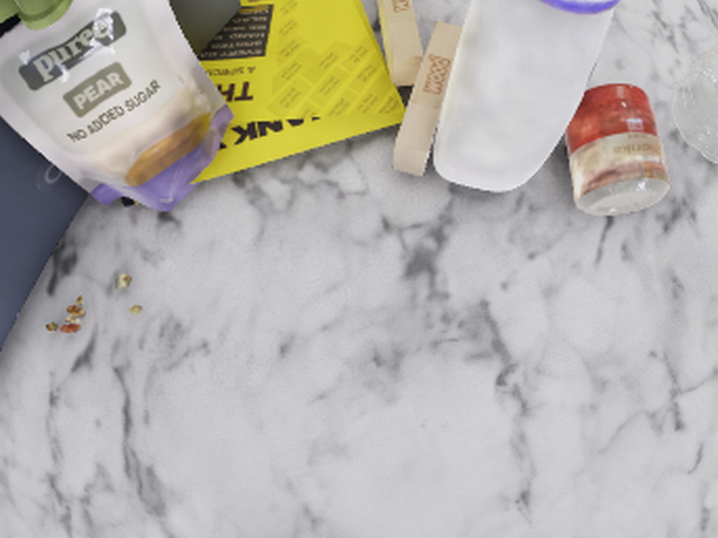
(1) The snack pouch at (101, 114) — depth? I need it in meters.
Solution: 0.167 m
(2) Would the small jar at (608, 155) be more than 0.4 m from the camera in this shot?
Solution: no
(3) Report the depth value at the white bottle at (530, 80). I need it in meters.
Solution: 0.130 m
(4) how far between the white bottle at (530, 80) and point (344, 432)
I need it in meters.
Solution: 0.159 m
(5) Which is nearest the camera out of point (497, 170) and point (612, 338)?
Solution: point (497, 170)
(6) Distance of the small jar at (608, 155) relative to the snack pouch at (101, 114)? I need it in meters.
Solution: 0.207 m
(7) Distance from point (193, 289) to point (338, 377)? I need it in meters.
Solution: 0.077 m
